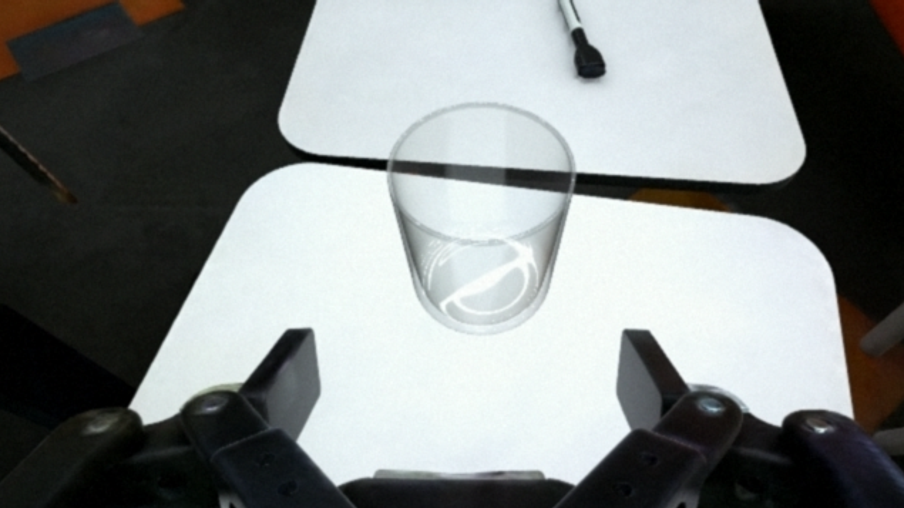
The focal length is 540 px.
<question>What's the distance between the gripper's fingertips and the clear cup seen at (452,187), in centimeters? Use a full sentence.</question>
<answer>The separation between the fingertips and the clear cup seen at (452,187) measures 14.8 centimetres.</answer>
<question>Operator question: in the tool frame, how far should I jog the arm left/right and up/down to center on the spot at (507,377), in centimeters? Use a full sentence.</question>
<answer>To line the gripper up with the spot at (507,377) in its own frame, it should move 1.8 centimetres right and 6.8 centimetres down.</answer>
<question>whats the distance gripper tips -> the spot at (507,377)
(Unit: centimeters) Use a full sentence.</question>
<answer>From the fingertips, the distance to the spot at (507,377) comes to 11.9 centimetres.</answer>
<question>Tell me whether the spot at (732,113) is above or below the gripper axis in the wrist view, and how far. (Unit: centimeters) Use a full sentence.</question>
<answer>In the gripper's frame, the spot at (732,113) sits relative to its pointing line, up or down, at 5.4 centimetres up.</answer>
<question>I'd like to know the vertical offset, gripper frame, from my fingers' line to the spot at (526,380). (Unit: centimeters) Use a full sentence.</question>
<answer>On the wrist cam picture, the spot at (526,380) is away from where the fingers aim, vertically, by 6.9 centimetres down.</answer>
